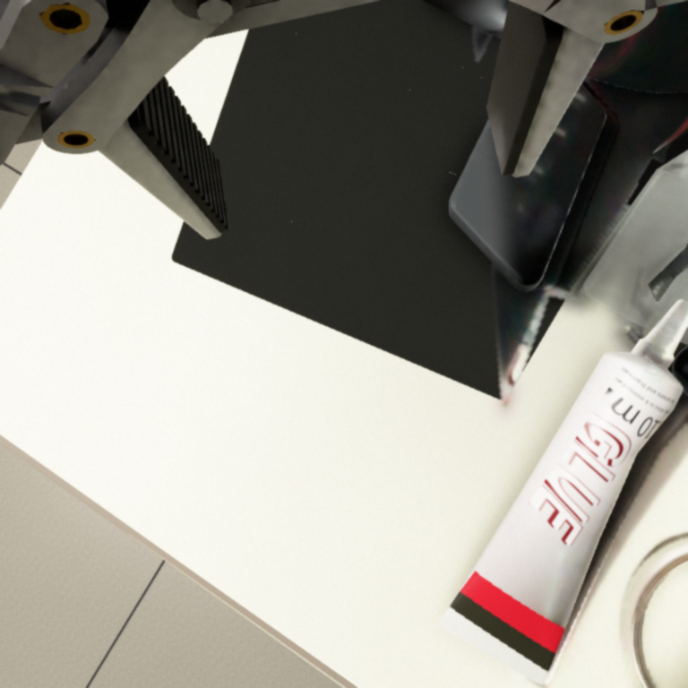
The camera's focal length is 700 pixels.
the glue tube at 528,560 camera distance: 0.306 meters.
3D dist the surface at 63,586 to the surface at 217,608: 0.261 meters.
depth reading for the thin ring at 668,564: 0.309 meters.
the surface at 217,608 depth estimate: 1.088 meters.
